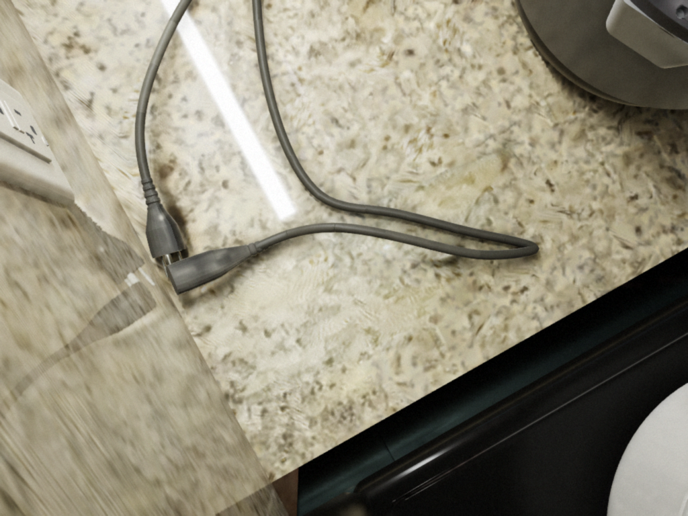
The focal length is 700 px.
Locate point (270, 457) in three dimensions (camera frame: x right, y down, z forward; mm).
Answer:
(-54, 148, 521)

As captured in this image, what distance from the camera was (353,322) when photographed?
530mm

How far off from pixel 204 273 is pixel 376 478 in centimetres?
18.6

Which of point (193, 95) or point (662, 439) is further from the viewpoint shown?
point (193, 95)

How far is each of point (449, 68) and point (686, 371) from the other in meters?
0.280

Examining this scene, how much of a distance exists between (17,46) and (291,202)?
212 millimetres

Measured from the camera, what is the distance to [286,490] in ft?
2.306

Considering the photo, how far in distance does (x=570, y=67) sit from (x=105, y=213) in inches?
13.27

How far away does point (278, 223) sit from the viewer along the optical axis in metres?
0.531

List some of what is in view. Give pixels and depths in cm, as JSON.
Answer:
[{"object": "power cord", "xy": [208, 269], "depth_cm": 49.9}]

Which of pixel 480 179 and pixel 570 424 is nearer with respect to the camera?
pixel 570 424

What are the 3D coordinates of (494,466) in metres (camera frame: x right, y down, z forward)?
(0.103, 0.142, 0.479)

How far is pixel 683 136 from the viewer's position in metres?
0.553

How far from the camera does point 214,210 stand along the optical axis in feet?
1.736

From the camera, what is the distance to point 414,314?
0.533m

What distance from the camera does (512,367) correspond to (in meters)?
0.593

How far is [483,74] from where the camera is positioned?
547 mm

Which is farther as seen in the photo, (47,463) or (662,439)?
(662,439)
